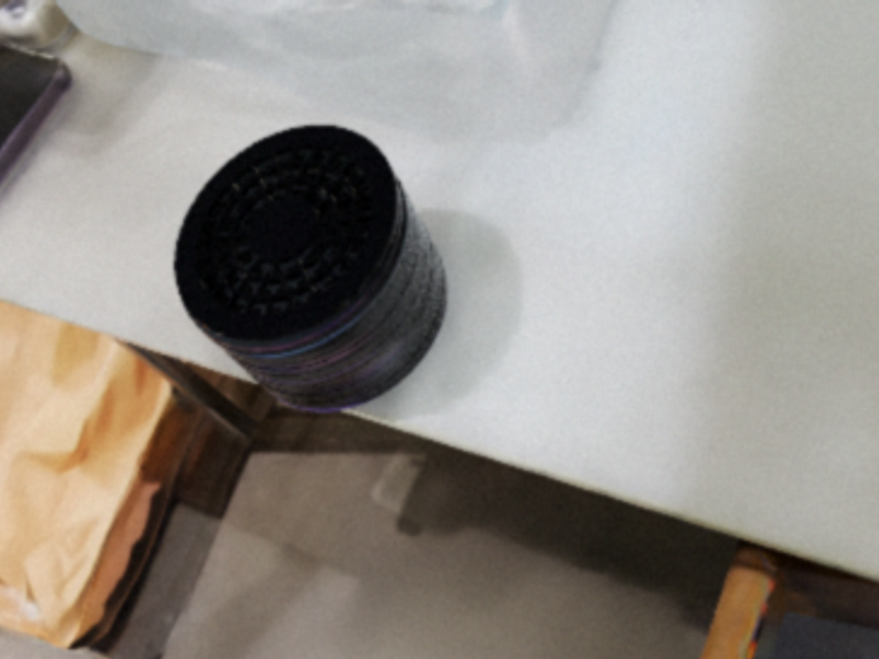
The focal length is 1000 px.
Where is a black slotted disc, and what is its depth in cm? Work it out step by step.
Location: (281, 245)
Edge pixels: (191, 313), (383, 152)
Size in pixels = √((383 − 191)² + (313 − 152)²) = 251 px
Actual size ≈ 10.0 cm
Depth = focal length × actual size / size in pixels = 1000 × 10.0 / 251 = 39.8 cm
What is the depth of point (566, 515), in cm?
80.2
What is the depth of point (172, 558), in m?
0.929
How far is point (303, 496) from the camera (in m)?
0.902
